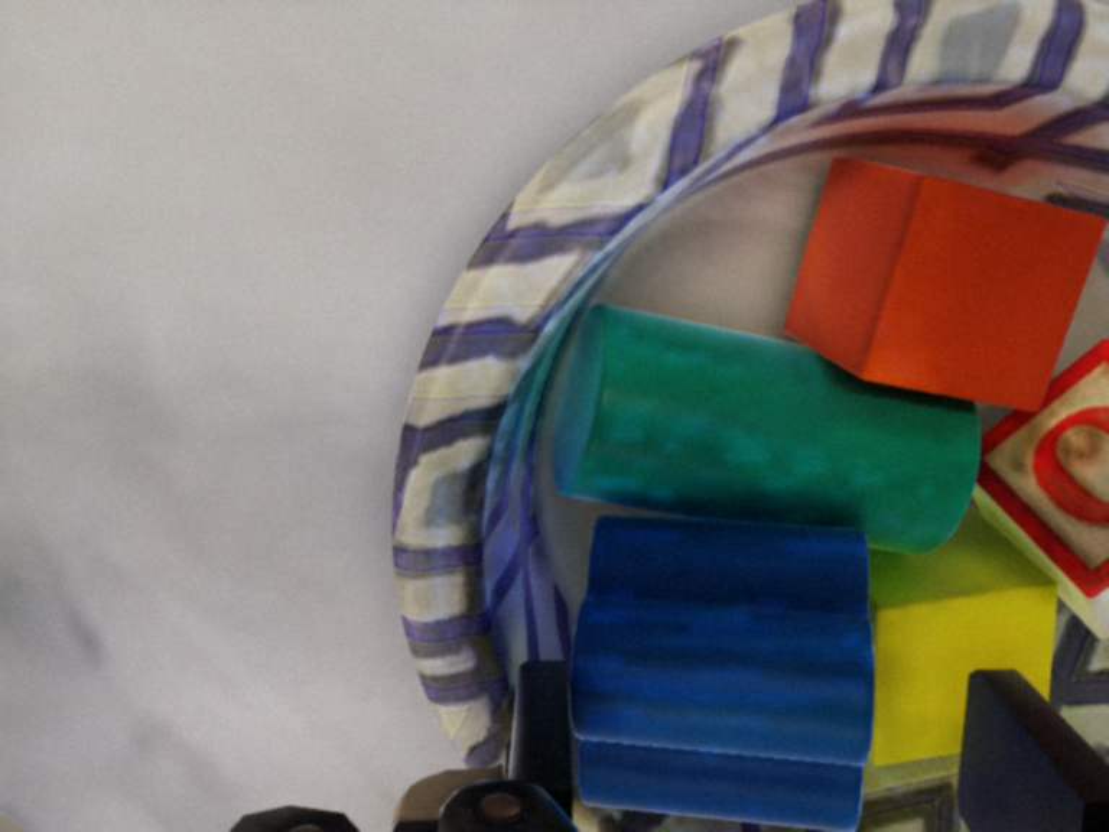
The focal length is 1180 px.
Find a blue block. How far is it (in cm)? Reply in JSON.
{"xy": [686, 618], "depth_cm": 16.2}
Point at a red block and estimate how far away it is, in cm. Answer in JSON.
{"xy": [1001, 288], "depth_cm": 16.5}
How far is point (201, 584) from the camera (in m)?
0.202
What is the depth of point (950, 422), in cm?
17.8
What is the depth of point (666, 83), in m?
0.148
